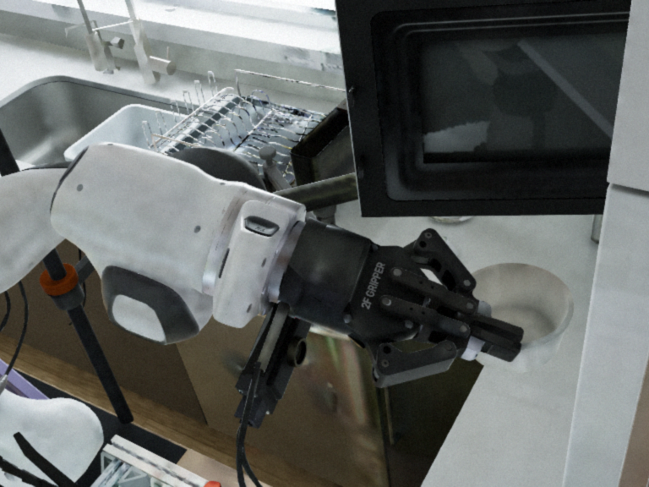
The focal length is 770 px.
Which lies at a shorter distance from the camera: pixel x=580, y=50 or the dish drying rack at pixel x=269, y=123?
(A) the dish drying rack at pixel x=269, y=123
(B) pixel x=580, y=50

B

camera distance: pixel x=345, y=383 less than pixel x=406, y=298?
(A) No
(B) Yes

A

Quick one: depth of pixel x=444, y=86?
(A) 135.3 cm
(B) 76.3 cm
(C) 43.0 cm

B

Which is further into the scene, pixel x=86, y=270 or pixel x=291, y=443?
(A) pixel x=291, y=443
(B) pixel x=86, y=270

A

